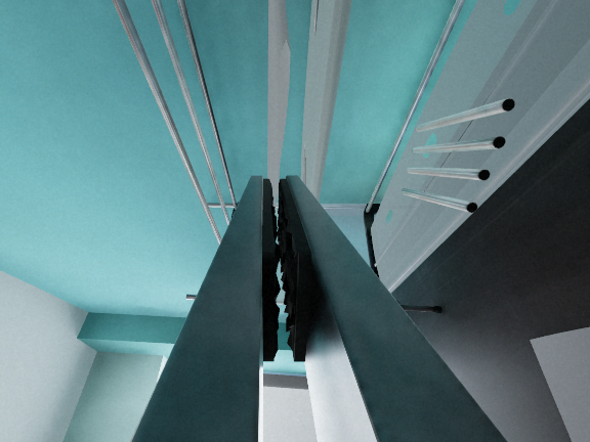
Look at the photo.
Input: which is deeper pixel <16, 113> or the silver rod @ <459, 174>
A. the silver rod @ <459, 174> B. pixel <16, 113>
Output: B.
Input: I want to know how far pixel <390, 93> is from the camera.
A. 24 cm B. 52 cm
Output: B.
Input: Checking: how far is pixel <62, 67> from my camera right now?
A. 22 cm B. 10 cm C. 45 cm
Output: C.
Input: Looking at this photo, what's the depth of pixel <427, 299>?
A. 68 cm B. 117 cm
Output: A.
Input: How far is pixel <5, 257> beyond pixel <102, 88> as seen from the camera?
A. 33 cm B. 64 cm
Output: B.
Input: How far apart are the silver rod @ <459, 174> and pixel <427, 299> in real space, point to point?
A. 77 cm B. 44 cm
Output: B.
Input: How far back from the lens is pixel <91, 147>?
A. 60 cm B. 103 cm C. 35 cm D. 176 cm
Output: A.
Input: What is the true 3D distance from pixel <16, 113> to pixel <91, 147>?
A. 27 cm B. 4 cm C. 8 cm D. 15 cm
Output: D.
